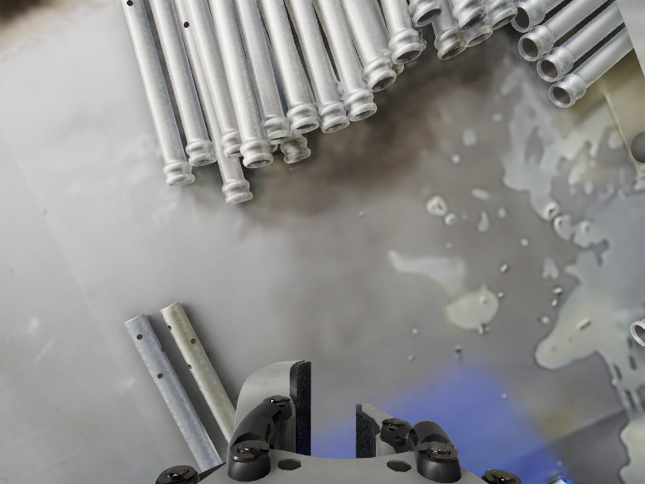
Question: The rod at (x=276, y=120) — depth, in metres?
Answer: It's roughly 0.175 metres from the lens.

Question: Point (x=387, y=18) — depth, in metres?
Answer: It's roughly 0.175 metres from the lens.

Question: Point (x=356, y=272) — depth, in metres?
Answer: It's roughly 0.208 metres from the lens.

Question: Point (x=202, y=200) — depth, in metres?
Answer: It's roughly 0.204 metres from the lens.

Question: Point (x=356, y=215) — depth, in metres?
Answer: It's roughly 0.205 metres from the lens.

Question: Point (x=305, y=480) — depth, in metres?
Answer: It's roughly 0.079 metres from the lens.

